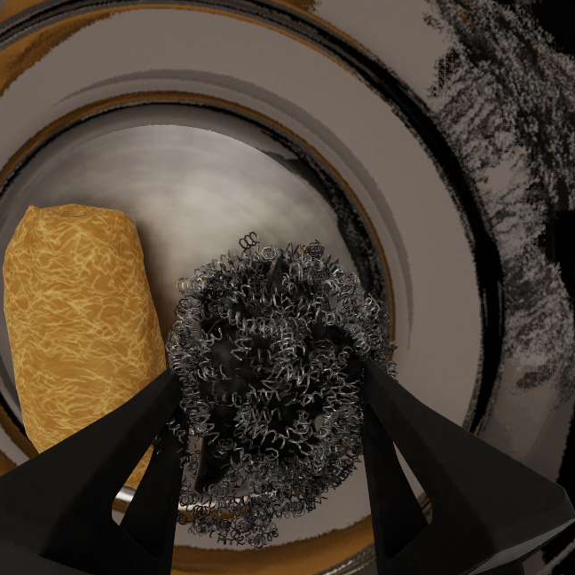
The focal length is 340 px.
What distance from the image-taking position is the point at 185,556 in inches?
5.94

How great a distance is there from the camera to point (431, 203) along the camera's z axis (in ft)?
0.342

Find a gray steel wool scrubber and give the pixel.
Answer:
(270, 323)

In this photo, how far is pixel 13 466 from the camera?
138 mm

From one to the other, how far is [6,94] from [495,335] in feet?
0.664

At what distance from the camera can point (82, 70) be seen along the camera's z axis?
9.7 cm

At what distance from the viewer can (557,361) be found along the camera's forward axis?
0.075 metres

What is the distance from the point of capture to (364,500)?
0.148 metres

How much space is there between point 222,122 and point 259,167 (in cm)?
2.8

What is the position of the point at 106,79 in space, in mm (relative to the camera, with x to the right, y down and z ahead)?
(-77, -89, 111)

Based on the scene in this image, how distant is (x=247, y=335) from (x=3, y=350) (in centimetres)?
16.9

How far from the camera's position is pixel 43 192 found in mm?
137

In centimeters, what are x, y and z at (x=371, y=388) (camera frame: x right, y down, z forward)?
(2.4, 2.9, 9.3)

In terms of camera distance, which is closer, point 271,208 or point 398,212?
point 398,212

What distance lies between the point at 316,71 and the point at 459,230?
6.6 centimetres

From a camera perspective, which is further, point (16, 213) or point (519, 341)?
point (16, 213)

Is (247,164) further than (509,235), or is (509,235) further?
(247,164)

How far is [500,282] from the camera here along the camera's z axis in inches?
3.71
